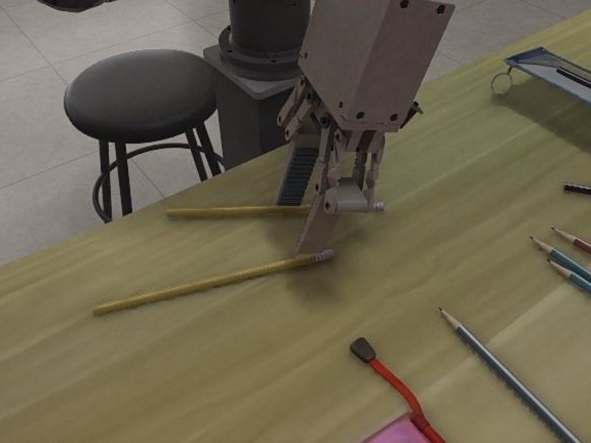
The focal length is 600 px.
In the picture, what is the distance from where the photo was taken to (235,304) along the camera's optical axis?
449 mm

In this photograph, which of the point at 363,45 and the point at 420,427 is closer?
the point at 363,45

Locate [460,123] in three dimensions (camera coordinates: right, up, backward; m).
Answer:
(0.169, 0.101, -0.616)

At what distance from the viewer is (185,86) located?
3.927 ft

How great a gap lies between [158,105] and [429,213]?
2.524 feet

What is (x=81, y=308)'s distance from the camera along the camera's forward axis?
1.457 feet

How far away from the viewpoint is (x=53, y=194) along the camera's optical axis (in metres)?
1.66

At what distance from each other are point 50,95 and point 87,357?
6.043ft

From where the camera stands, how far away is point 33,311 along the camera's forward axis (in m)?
0.44

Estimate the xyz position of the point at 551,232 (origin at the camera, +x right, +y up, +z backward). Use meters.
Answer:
(0.214, -0.009, -0.502)

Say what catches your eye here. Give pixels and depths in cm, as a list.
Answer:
- blue pen pouch (535, 65): 64.1 cm
- yellow pencil (232, 276): 45.9 cm
- teal pencil (565, 259): 47.0 cm

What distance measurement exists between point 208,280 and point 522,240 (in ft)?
0.85

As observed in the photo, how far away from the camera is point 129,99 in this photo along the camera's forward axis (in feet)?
3.81

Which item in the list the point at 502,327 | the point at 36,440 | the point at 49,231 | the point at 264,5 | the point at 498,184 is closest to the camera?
the point at 36,440

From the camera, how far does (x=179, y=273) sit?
0.47 meters

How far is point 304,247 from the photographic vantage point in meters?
0.42

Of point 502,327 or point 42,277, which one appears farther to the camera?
point 42,277

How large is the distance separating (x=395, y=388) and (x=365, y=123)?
6.91 inches
